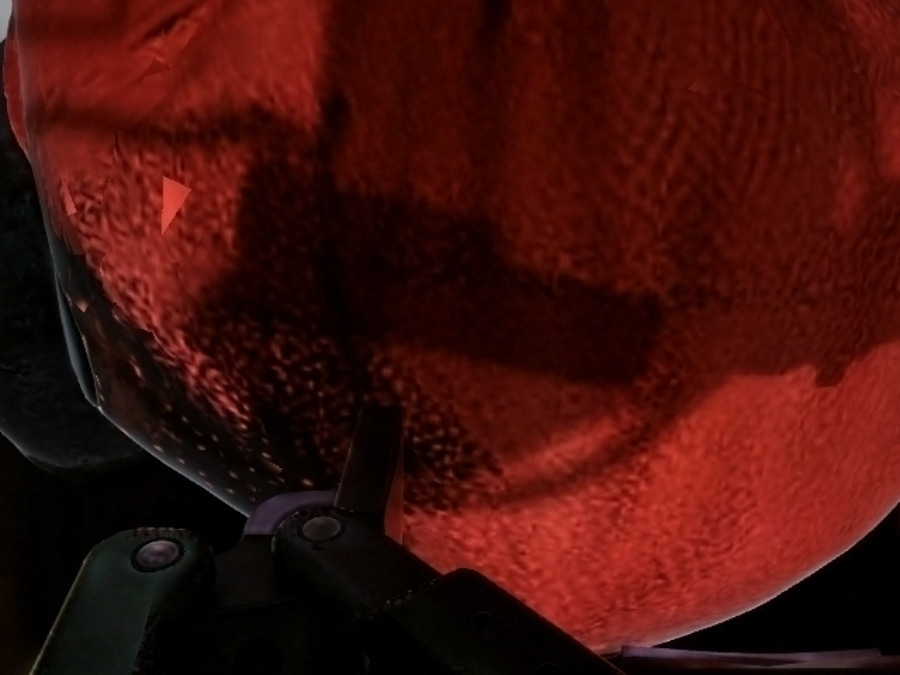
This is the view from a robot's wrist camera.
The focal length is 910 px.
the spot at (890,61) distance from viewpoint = 19 cm
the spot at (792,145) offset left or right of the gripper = 3 cm right
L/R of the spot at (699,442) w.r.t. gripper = right
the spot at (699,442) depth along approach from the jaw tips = 3 cm
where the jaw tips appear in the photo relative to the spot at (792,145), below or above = below
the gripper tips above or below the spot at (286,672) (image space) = above
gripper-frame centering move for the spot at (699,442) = 2 cm right; 2 cm down
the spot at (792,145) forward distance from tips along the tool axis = 3 cm
